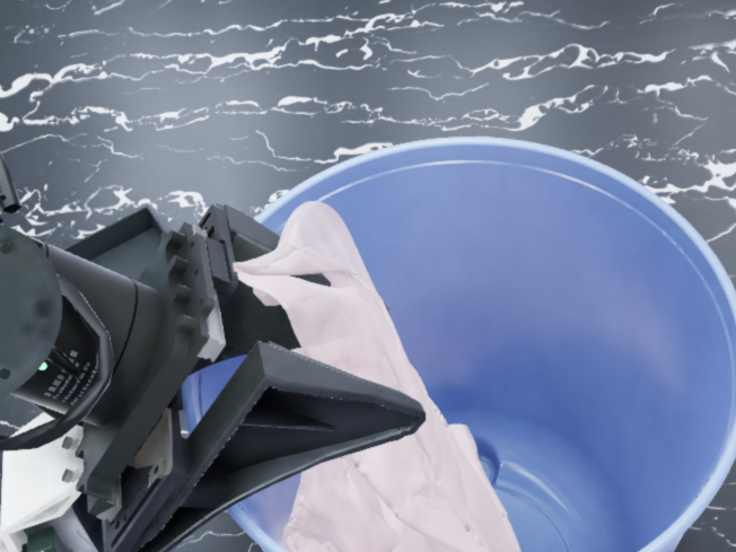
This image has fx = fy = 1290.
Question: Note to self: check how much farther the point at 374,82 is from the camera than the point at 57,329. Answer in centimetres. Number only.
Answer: 64.3

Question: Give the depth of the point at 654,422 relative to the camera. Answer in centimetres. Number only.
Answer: 69.1

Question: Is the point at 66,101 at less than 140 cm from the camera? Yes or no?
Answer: Yes.

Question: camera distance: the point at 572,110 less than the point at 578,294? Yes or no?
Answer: No.

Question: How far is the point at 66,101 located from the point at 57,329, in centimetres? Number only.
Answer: 69.6

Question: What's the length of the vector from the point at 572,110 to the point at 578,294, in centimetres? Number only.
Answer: 34.0

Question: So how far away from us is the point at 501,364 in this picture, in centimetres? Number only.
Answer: 76.9

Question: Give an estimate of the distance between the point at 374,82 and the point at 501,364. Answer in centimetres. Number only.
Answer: 34.6

